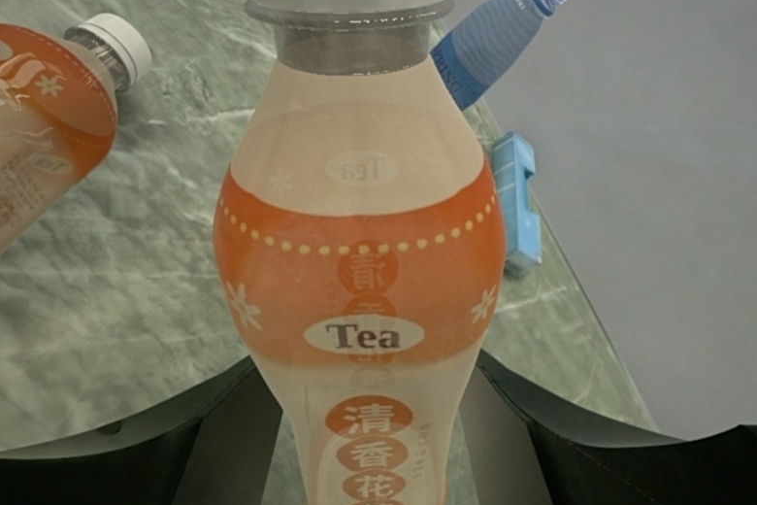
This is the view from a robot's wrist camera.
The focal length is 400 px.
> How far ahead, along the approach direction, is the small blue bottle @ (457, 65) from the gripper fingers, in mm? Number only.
291
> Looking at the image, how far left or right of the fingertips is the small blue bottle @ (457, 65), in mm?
right: 72
